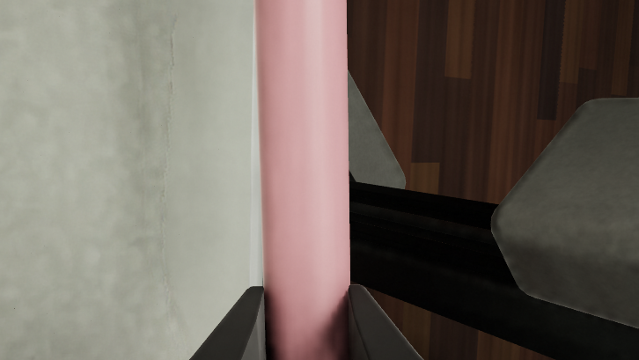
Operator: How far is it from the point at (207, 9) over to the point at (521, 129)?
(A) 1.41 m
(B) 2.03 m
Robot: A
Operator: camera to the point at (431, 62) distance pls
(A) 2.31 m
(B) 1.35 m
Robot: B
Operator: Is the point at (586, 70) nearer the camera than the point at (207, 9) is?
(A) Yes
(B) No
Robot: B
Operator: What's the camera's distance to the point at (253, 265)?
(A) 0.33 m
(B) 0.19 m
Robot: A
